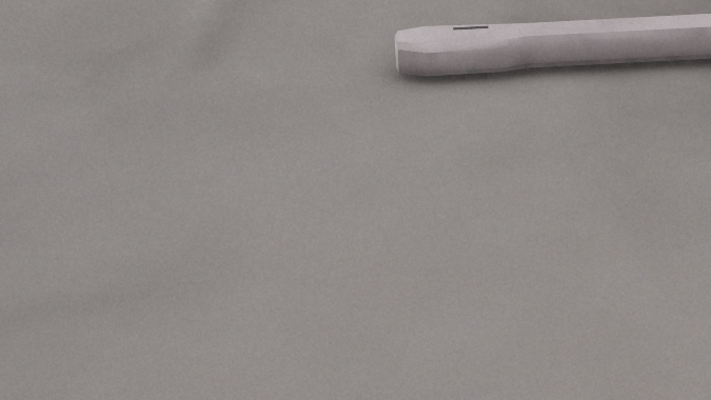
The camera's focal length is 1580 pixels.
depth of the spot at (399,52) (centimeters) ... 48
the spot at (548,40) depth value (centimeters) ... 47
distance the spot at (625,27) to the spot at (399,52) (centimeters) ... 7
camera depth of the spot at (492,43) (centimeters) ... 47
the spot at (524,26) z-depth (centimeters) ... 48
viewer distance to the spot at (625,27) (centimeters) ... 48
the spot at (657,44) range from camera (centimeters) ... 47
